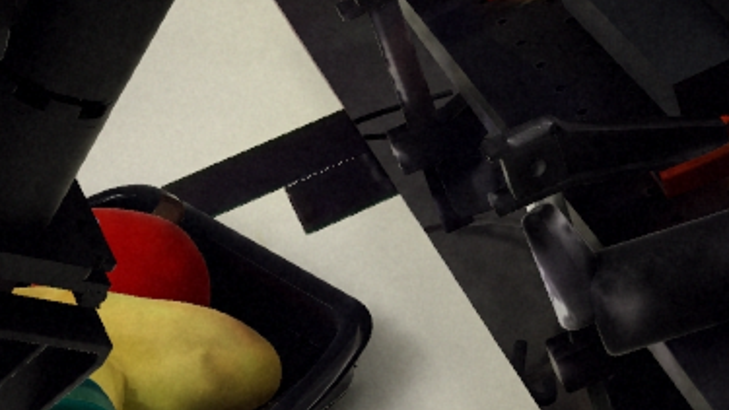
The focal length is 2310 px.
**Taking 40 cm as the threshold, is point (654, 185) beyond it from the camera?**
Yep

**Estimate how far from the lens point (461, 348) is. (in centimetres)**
~102.3 cm

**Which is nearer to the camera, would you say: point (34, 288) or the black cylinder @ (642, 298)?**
The black cylinder @ (642, 298)

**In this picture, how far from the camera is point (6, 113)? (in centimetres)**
~71.9 cm

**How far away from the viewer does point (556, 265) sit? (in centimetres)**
~85.2 cm

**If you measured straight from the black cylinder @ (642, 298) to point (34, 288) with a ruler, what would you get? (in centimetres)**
~29.9 cm

